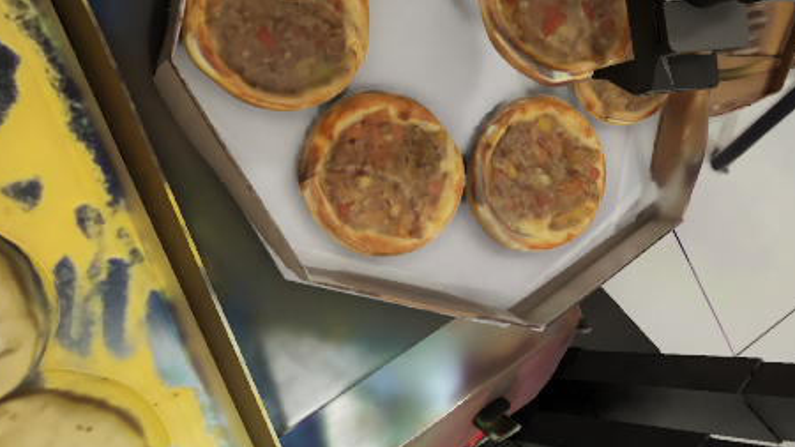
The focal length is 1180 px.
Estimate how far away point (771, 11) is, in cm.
182.7
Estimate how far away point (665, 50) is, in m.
0.647
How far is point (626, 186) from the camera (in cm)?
84.0
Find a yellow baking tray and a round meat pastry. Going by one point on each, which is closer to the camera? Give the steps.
Yellow baking tray: pixel (55, 165), depth ≈ 65.3 cm
Round meat pastry: pixel (391, 152), depth ≈ 73.7 cm
Comparison: 65.3 < 73.7
Closer: yellow baking tray
